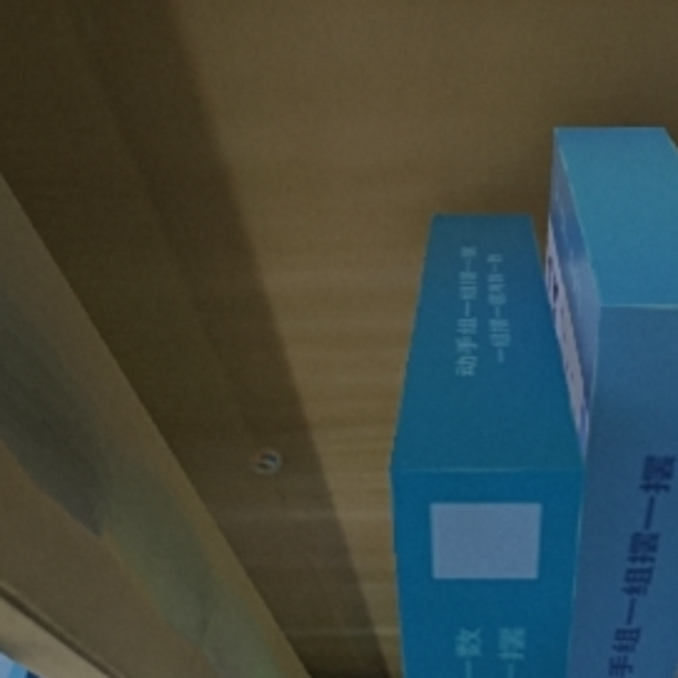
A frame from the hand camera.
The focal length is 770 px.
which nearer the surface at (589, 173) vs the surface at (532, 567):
The surface at (532, 567).
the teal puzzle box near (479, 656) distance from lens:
11.4 cm.
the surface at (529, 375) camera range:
12.0 cm.
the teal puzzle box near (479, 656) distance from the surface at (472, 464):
3.5 cm.
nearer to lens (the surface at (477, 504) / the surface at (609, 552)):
The surface at (477, 504).
